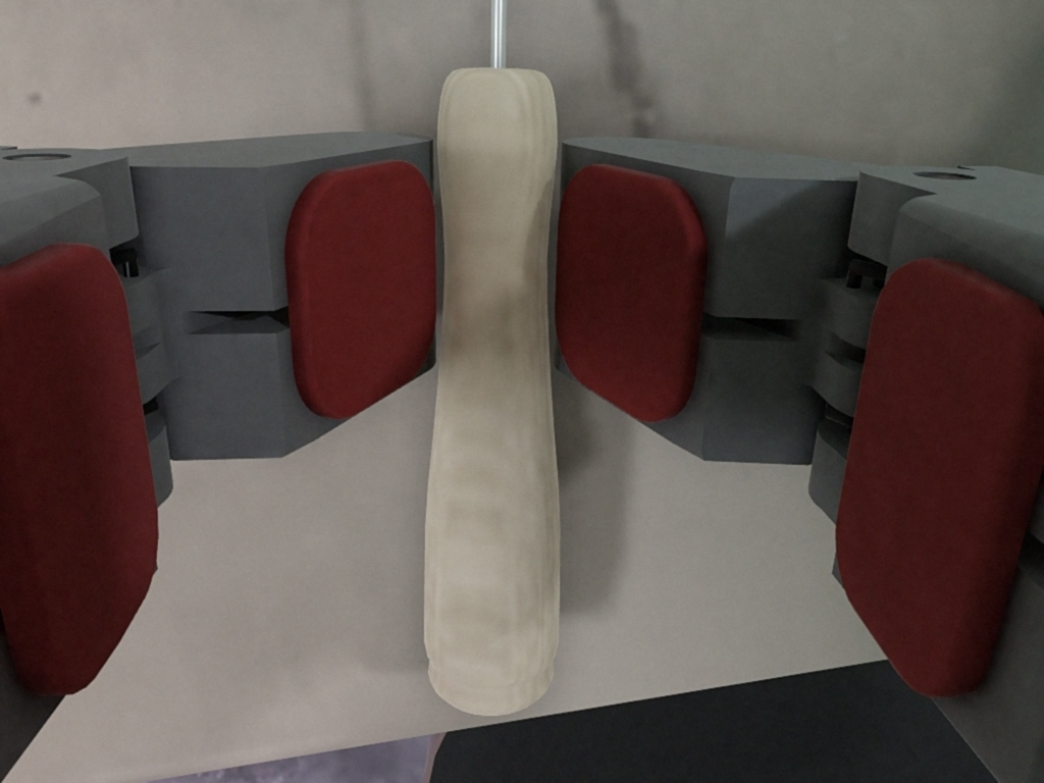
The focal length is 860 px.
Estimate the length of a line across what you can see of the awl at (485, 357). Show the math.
Real span ~ 1.7 cm
Opposite edges: (439, 357), (549, 357)
Span in pixels = 549 - 439 = 110 px
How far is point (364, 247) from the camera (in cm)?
10.7
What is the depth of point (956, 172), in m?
0.090
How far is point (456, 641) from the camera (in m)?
0.136
